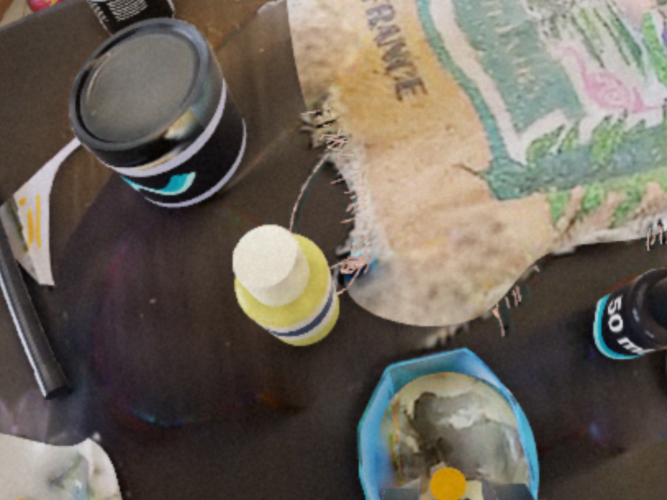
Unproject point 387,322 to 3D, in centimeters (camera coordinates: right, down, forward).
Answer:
(2.6, 3.5, 26.5)

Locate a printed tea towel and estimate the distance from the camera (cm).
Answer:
[512, 145], 28.2 cm

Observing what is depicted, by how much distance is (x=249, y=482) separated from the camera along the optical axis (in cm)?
24.9

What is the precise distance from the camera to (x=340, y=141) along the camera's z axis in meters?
0.294

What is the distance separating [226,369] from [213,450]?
0.040 m

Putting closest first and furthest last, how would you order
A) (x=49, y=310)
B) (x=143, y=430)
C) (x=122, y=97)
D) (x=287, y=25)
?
(x=122, y=97) → (x=143, y=430) → (x=49, y=310) → (x=287, y=25)

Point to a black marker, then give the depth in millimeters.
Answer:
(41,356), 264 millimeters

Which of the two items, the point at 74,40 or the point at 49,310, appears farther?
the point at 74,40

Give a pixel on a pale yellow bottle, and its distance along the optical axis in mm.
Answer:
(320, 312), 213 mm

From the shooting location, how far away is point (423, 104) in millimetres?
295

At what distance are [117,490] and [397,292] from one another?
174mm

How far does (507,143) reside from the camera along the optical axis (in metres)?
0.283

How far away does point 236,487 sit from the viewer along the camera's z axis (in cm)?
24.9

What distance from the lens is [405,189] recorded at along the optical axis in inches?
11.09

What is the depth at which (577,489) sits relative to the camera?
9.07 inches

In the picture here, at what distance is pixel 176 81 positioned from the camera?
232 millimetres

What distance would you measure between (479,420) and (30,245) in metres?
0.266

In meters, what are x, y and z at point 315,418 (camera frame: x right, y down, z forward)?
(-0.009, 0.079, 0.255)

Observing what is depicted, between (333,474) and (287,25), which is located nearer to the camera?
(333,474)
